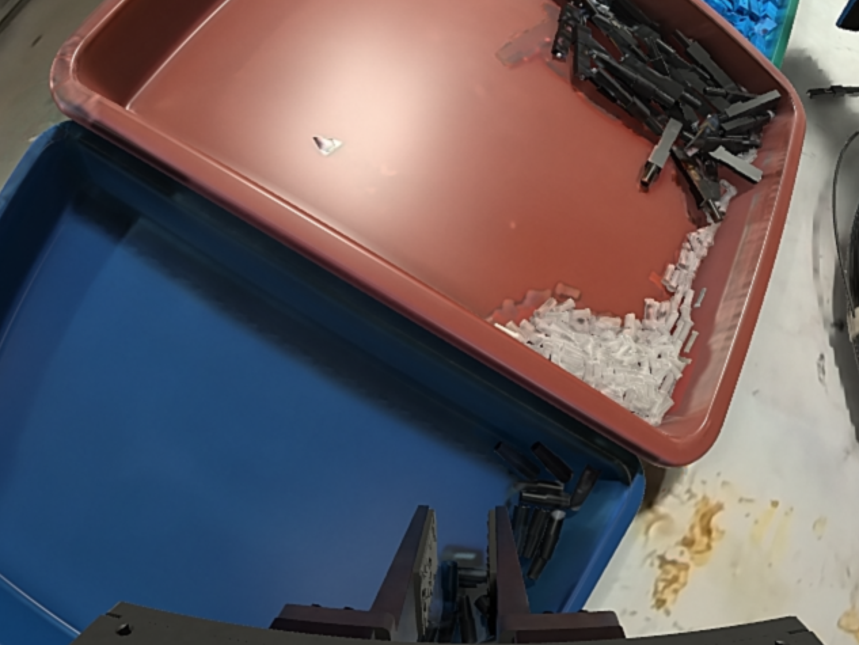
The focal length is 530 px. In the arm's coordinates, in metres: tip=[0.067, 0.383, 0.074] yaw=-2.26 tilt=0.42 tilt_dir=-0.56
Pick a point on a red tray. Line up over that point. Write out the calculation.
Red tray: pixel (543, 205)
Spot straight below the gripper: (475, 530)
Error right in the picture ~ 0.035 m
Error up in the picture ~ 0.161 m
Picture right, in the arm's axes = (cos(yaw), sin(yaw)) = (cos(-2.26), sin(-2.26)) = (-0.636, -0.772)
Picture up, in the arm's axes = (-sin(yaw), cos(yaw)) = (0.772, -0.636)
Move = error right * picture right + error up * picture up = 0.035 * (-0.636, -0.772) + 0.161 * (0.772, -0.636) = (0.102, -0.129) m
New position = tip + move = (0.067, 0.383) + (0.102, -0.129) = (0.169, 0.254) m
Distance to move = sqrt(0.102**2 + (-0.129)**2) = 0.164 m
Lined up already (within 0.02 m)? 0.164 >= 0.02, so no
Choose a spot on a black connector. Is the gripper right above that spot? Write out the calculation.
Black connector: pixel (626, 63)
Spot straight below the gripper: (475, 530)
Error right in the picture ~ 0.089 m
Error up in the picture ~ 0.259 m
Picture right, in the arm's axes = (cos(yaw), sin(yaw)) = (cos(-2.26), sin(-2.26)) = (-0.636, -0.772)
Picture up, in the arm's axes = (-sin(yaw), cos(yaw)) = (0.772, -0.636)
Move = error right * picture right + error up * picture up = 0.089 * (-0.636, -0.772) + 0.259 * (0.772, -0.636) = (0.143, -0.233) m
New position = tip + move = (0.067, 0.383) + (0.143, -0.233) = (0.210, 0.150) m
Distance to move = sqrt(0.143**2 + (-0.233)**2) = 0.273 m
Lined up (within 0.02 m)? 0.273 >= 0.02, so no
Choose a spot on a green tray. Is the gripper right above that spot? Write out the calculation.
Green tray: pixel (776, 56)
Spot straight below the gripper: (475, 530)
Error right in the picture ~ 0.211 m
Error up in the picture ~ 0.305 m
Picture right, in the arm's axes = (cos(yaw), sin(yaw)) = (cos(-2.26), sin(-2.26)) = (-0.636, -0.772)
Picture up, in the arm's axes = (-sin(yaw), cos(yaw)) = (0.772, -0.636)
Move = error right * picture right + error up * picture up = 0.211 * (-0.636, -0.772) + 0.305 * (0.772, -0.636) = (0.101, -0.357) m
New position = tip + move = (0.067, 0.383) + (0.101, -0.357) = (0.168, 0.026) m
Distance to move = sqrt(0.101**2 + (-0.357)**2) = 0.371 m
Lined up (within 0.02 m)? 0.371 >= 0.02, so no
